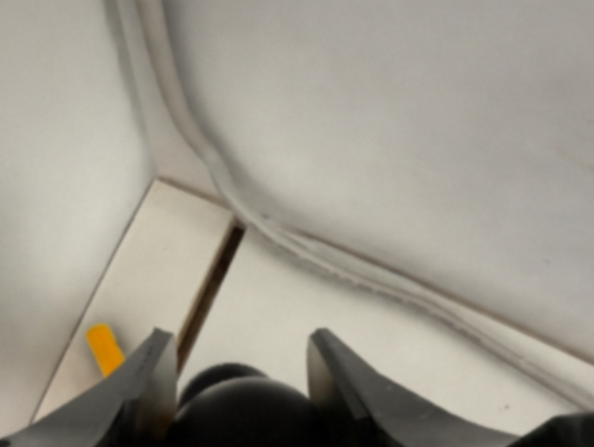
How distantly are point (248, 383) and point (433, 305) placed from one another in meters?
0.21

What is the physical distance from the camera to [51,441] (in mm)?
74

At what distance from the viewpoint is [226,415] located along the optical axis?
0.10 m

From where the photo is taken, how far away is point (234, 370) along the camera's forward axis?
206mm

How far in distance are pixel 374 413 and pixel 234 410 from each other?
0.95 inches

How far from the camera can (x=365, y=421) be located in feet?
0.29

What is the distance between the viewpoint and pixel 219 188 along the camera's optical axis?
276mm

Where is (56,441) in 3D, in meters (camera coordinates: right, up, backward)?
(-0.032, -0.029, -0.074)

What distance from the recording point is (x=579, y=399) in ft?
0.96

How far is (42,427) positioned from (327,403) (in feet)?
0.19

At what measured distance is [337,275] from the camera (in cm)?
30.3

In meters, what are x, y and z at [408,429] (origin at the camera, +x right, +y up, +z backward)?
(0.016, -0.028, -0.081)

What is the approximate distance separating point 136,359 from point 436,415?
0.06m

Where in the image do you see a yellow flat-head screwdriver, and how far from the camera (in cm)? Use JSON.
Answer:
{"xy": [103, 335], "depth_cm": 27.3}

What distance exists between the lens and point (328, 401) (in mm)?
114
